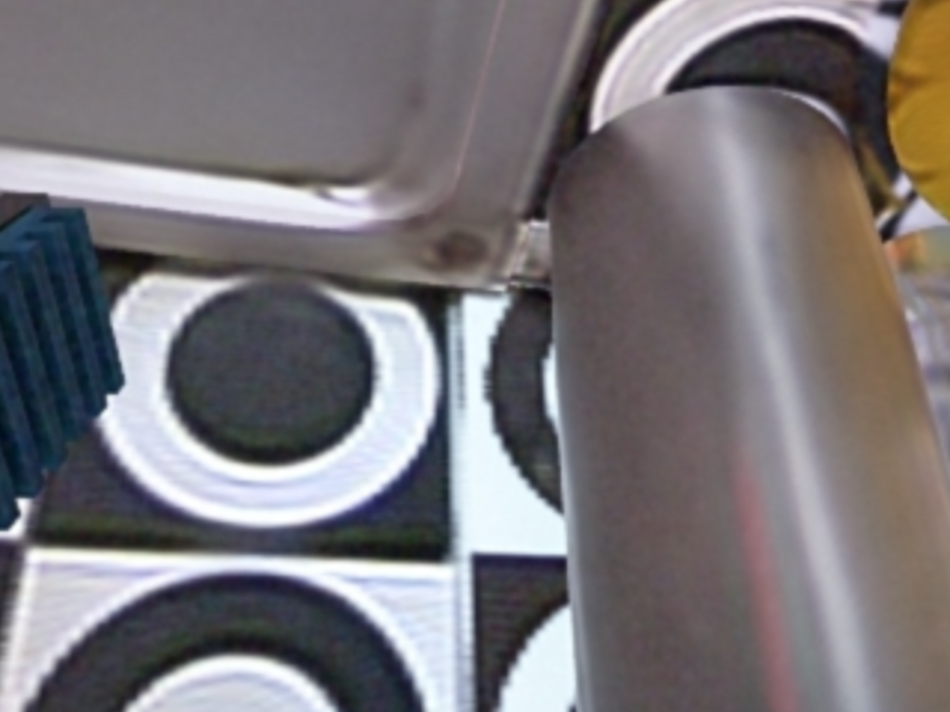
Operator: If the end effector should aim straight at the steel utensil cup at pixel (722, 342), what in-plane move is needed, in inches?
Robot: 1.2 inches to the right and 2.1 inches down should do it.
Operator: Check the distance from my fingertips to pixel (903, 126). (Unit: inches)
Robot: Something like 7.3 inches.
Operator: Relative to the gripper, how far over to the left or right is pixel (912, 167), in inches?
Robot: From here, 3.5 inches to the right.
